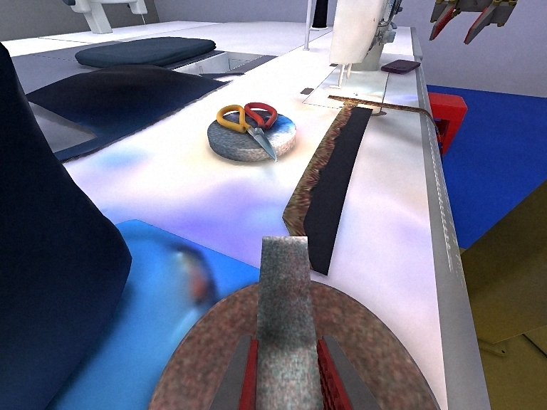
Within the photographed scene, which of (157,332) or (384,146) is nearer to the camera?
(157,332)

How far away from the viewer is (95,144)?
13.99 inches

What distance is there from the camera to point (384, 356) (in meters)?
0.132

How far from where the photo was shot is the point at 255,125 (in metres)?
0.369

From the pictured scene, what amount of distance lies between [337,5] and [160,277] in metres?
0.539

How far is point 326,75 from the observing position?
675 mm

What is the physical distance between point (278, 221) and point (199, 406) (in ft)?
0.537

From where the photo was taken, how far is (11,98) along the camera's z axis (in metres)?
0.089

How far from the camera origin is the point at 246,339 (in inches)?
3.53

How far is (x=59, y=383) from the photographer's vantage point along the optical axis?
130mm

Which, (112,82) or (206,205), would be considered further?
(112,82)

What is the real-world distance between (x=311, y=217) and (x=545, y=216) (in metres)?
0.443

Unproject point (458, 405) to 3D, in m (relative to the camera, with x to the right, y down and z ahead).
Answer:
(0.117, 0.127, 0.135)

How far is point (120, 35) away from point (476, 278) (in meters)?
2.069

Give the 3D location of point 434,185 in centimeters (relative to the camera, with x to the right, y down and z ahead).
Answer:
(22.0, -2.7, 29.1)

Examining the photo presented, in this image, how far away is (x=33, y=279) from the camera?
0.364ft

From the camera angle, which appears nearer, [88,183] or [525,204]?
[88,183]
